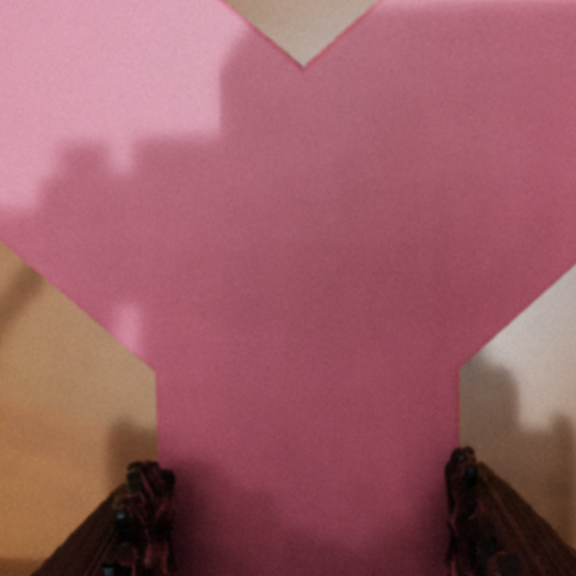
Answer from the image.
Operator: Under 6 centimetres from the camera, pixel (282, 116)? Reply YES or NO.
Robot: NO
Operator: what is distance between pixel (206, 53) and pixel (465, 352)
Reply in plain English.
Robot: Approximately 4.1 centimetres.
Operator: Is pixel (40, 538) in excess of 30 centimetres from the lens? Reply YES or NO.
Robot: NO
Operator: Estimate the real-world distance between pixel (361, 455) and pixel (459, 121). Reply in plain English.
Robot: roughly 3.6 centimetres
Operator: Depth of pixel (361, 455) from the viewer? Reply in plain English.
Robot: Roughly 9.5 centimetres.
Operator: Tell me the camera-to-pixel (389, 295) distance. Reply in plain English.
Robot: About 9.3 centimetres from the camera.
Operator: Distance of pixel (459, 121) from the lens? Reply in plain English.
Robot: About 9.0 centimetres from the camera.
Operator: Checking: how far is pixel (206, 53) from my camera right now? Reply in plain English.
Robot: 8.9 centimetres from the camera.
